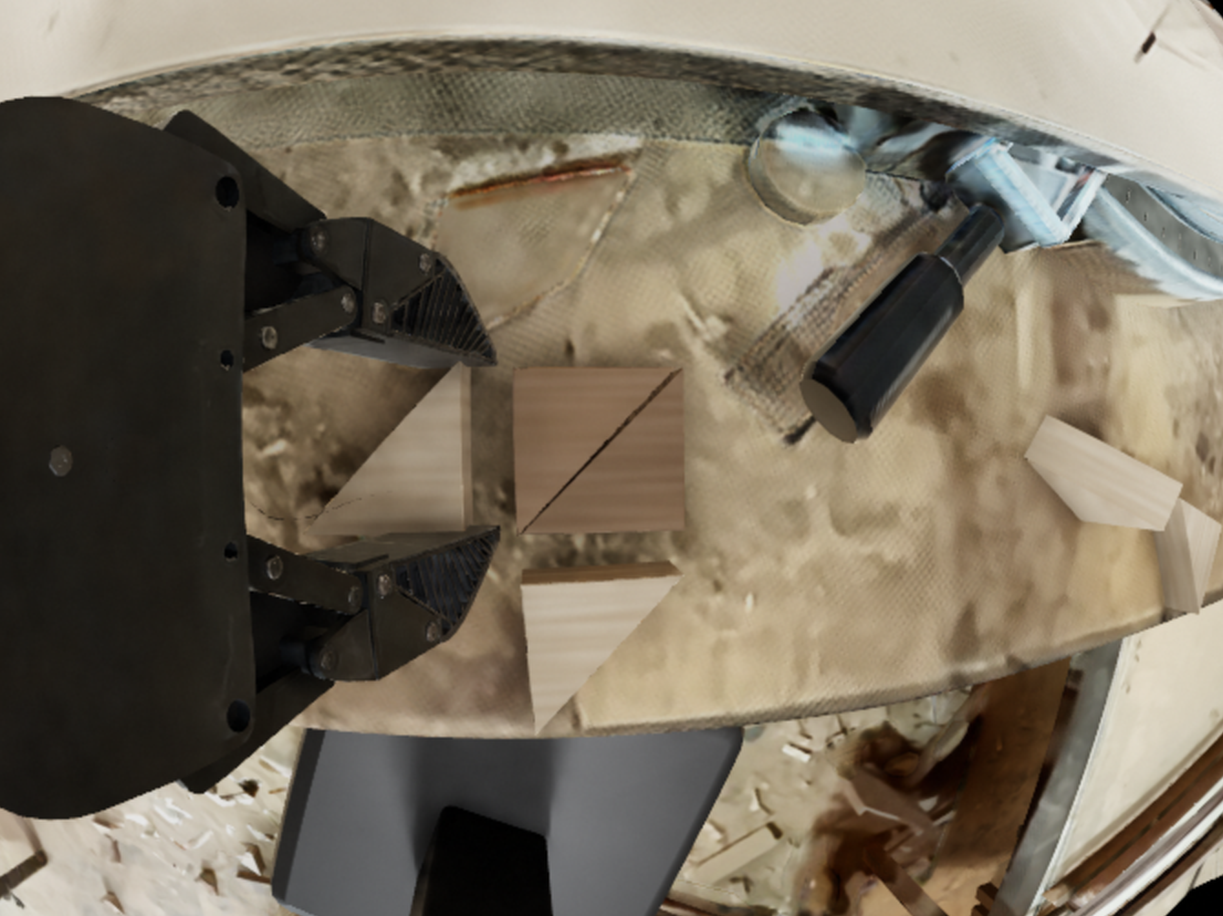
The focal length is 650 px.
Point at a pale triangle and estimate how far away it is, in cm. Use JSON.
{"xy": [433, 480], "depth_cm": 17.1}
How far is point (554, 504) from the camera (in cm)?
18.7
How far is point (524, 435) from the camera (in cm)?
18.6
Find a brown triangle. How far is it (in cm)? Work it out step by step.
Pixel: (559, 420)
Edges: (513, 372), (596, 451)
Span in pixels = sqrt((596 - 513)^2 + (451 - 372)^2) = 115 px
Actual span: about 3.4 cm
Depth = focal length * actual span / span in pixels = 650 * 3.4 / 115 = 19.2 cm
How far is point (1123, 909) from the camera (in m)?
0.73
